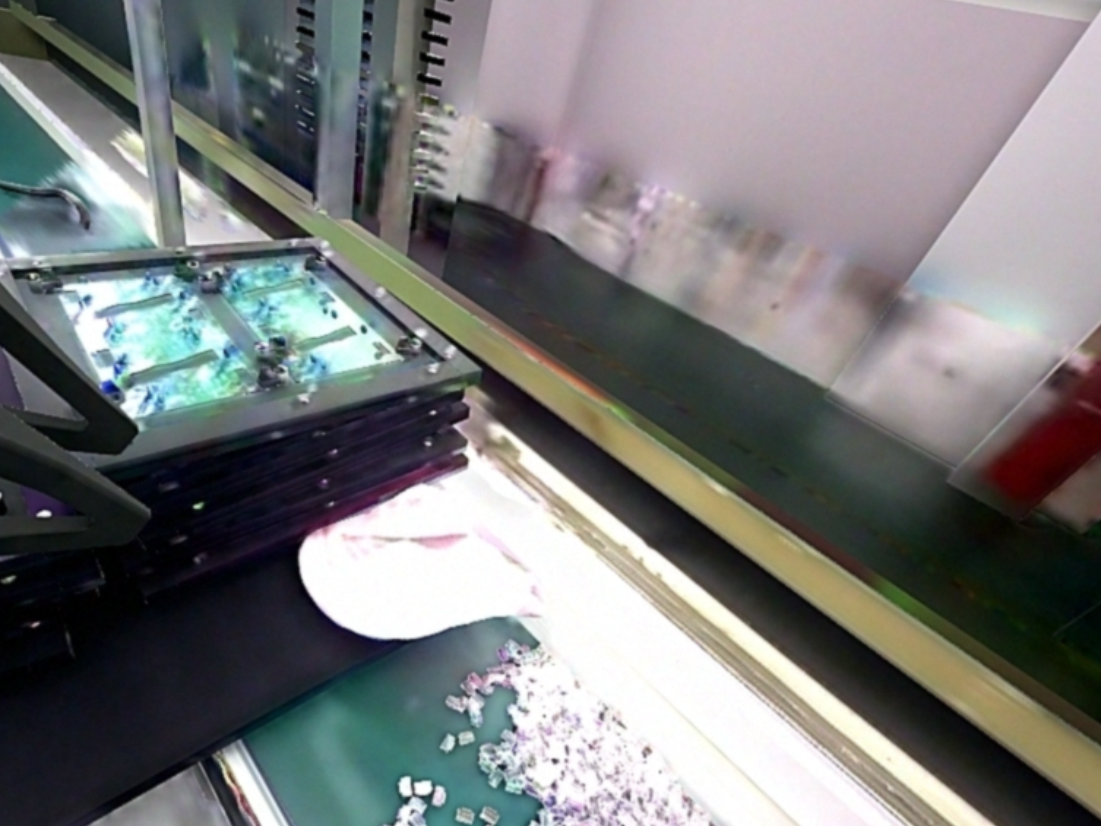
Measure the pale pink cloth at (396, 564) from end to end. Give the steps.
Real size ≈ 13.7 cm
Edge pixels: (303, 579), (498, 548)
Size in pixels = √((498 − 303)² + (579 − 548)²) = 197 px
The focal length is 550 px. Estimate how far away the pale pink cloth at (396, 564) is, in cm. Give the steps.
Depth = focal length × real size ÷ size in pixels = 550 × 13.7 ÷ 197 = 38.2 cm
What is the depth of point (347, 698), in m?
0.35
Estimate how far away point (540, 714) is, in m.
0.37
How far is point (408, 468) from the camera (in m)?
0.45
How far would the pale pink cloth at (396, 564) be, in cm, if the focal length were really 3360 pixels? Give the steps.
Depth = focal length × real size ÷ size in pixels = 3360 × 13.7 ÷ 197 = 233.7 cm
